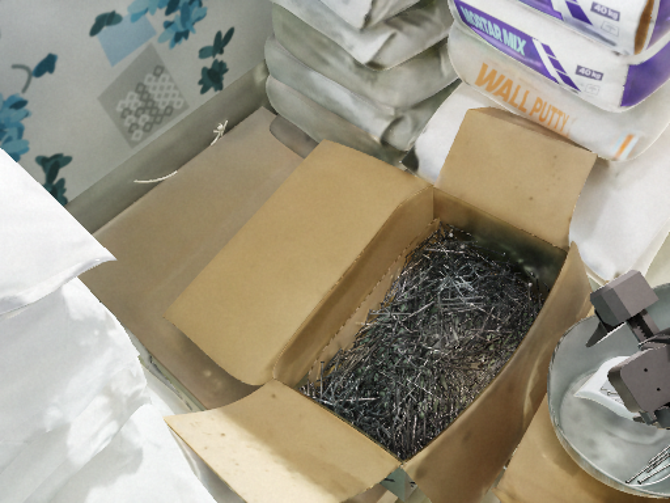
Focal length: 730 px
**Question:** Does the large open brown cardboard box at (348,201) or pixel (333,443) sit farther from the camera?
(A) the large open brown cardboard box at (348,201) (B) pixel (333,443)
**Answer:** A

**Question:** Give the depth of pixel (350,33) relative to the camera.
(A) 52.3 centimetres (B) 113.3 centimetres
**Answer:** B

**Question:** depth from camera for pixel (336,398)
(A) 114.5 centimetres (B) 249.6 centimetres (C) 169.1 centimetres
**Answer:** A

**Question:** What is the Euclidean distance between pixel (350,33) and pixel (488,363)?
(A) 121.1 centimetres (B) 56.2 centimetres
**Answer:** B

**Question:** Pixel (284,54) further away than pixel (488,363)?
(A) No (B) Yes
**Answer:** B

